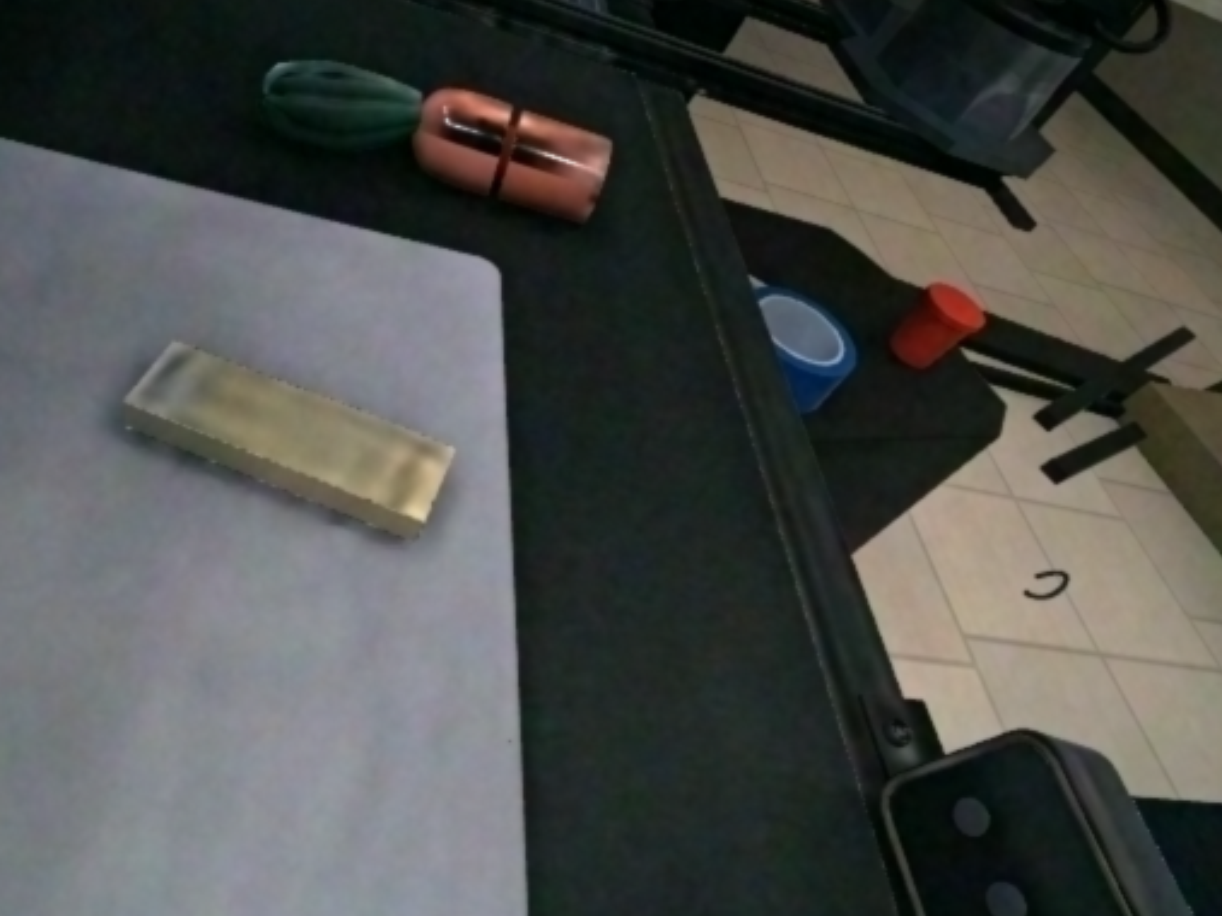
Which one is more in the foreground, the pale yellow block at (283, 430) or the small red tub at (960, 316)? The pale yellow block.
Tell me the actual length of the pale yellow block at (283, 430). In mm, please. 78 millimeters.
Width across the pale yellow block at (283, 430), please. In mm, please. 27 millimeters.
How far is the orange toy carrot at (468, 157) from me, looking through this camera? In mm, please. 302 millimeters.
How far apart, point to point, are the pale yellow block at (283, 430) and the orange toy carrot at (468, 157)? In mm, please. 154 millimeters.
